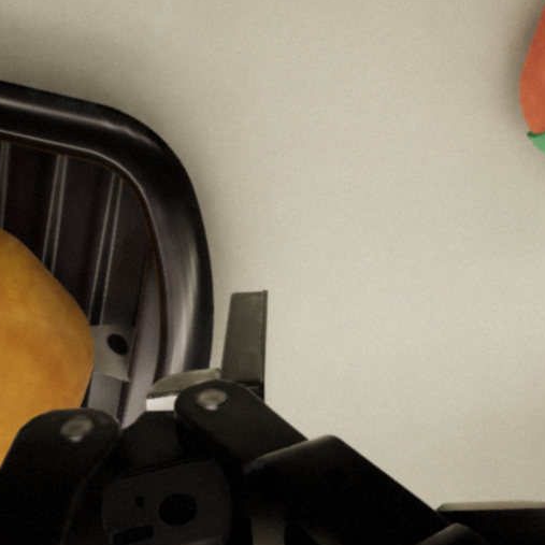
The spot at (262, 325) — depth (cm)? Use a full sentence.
From where the picture was taken, the spot at (262, 325) is about 14.9 centimeters away.
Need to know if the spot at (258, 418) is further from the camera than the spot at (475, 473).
No
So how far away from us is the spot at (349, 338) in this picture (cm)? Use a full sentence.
The spot at (349, 338) lies at roughly 28.6 centimeters from the camera.
